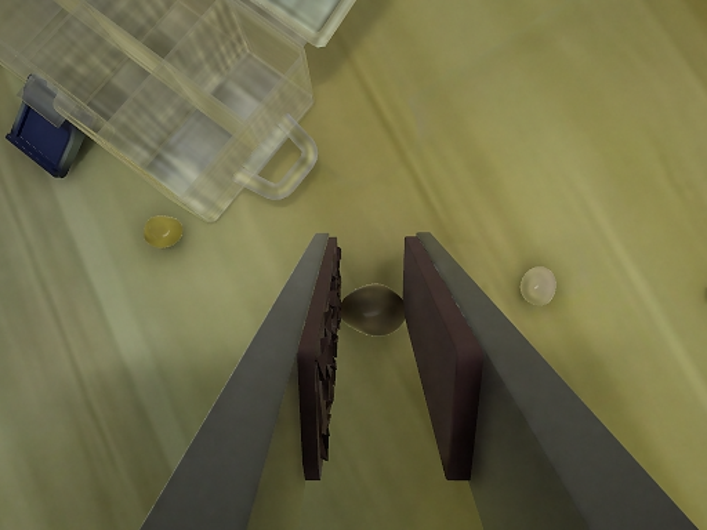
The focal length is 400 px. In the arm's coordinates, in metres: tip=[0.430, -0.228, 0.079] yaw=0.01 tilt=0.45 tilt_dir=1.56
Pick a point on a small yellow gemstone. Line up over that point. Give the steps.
Small yellow gemstone: at (167, 227)
Spot straight below the gripper: (367, 286)
Error right in the picture ≈ -0.070 m
Error up in the picture ≈ 0.021 m
Picture right, in the arm's axes = (cos(yaw), sin(yaw)) = (cos(0.01), sin(0.01)) = (1.000, 0.010)
Picture up, in the arm's axes = (-sin(yaw), cos(yaw)) = (-0.010, 1.000)
Move = error right · picture right + error up · picture up = -0.070 · (1.000, 0.010) + 0.021 · (-0.010, 1.000) = (-0.070, 0.020) m
Target = tip + move = (0.430, -0.228) + (-0.070, 0.020) = (0.360, -0.208) m
Distance to move = √((-0.070)² + 0.020²) = 0.073 m
Lined up already (within 0.02 m)? 0.073 ≥ 0.02, so no
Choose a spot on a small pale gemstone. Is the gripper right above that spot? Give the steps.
Small pale gemstone: at (537, 290)
Spot straight below the gripper: (367, 286)
Error right in the picture ≈ 0.057 m
Error up in the picture ≈ -0.003 m
Picture right, in the arm's axes = (cos(yaw), sin(yaw)) = (cos(0.01), sin(0.01)) = (1.000, 0.010)
Picture up, in the arm's axes = (-sin(yaw), cos(yaw)) = (-0.010, 1.000)
Move = error right · picture right + error up · picture up = 0.057 · (1.000, 0.010) + (-0.003) · (-0.010, 1.000) = (0.057, -0.002) m
Target = tip + move = (0.430, -0.228) + (0.057, -0.002) = (0.487, -0.230) m
Distance to move = √(0.057² + (-0.002)²) = 0.057 m
Lined up (within 0.02 m)? 0.057 ≥ 0.02, so no
